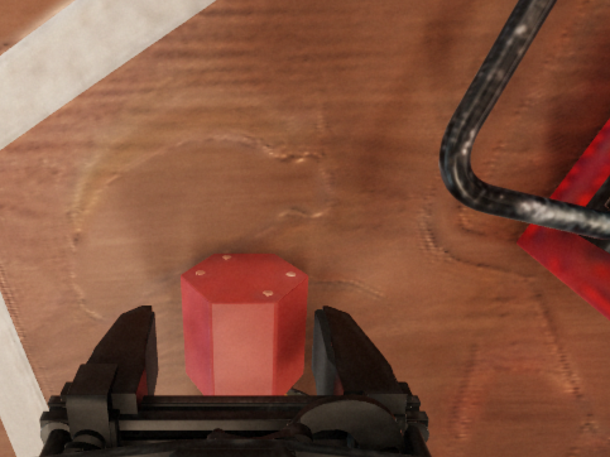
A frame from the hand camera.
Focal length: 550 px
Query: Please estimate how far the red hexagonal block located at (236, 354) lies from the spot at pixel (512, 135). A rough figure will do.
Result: 0.12 m.
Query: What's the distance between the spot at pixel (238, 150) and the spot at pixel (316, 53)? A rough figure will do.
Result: 0.04 m.
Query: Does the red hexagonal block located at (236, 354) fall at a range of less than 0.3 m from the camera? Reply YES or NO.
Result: YES.
